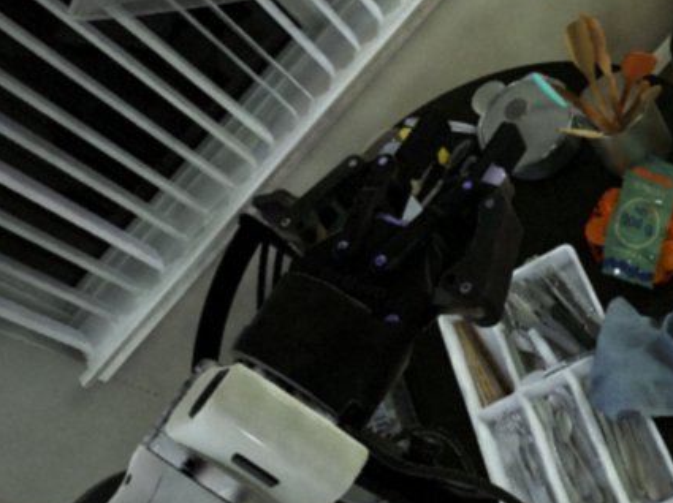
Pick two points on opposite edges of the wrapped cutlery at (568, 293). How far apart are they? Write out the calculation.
Actual size: about 18.4 cm
Edge pixels: (532, 256), (601, 327)
Size in pixels = sqrt((601 - 532)^2 + (327 - 256)^2) = 99 px
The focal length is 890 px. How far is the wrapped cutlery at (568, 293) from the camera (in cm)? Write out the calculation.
Distance = focal length * actual size / size in pixels = 890 * 18.4 / 99 = 165.4 cm
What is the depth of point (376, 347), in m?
0.403
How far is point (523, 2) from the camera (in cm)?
216.7
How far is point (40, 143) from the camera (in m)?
1.676
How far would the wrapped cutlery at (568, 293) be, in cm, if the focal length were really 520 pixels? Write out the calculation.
Distance = focal length * actual size / size in pixels = 520 * 18.4 / 99 = 96.6 cm
